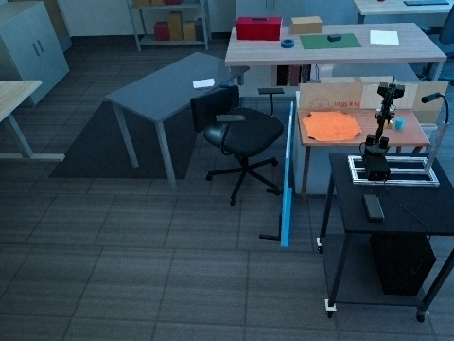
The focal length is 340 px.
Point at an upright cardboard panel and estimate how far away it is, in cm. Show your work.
Position in the image: (354, 94)
Opposite edges: (340, 82), (341, 109)
Apparent size = sqrt((341 - 340)^2 + (109 - 82)^2) = 27 px
Physical size ≈ 16.6 cm
Distance = focal length * physical size / apparent size = 340 * 16.6 / 27 = 209.0 cm
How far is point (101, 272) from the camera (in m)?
2.20
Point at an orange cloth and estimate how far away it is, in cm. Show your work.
Position in the image: (326, 124)
Opposite edges: (305, 127), (358, 125)
Apparent size = sqrt((358 - 305)^2 + (127 - 125)^2) = 53 px
Physical size ≈ 29.8 cm
Distance = focal length * physical size / apparent size = 340 * 29.8 / 53 = 191.2 cm
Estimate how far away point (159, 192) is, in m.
2.74
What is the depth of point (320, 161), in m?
2.37
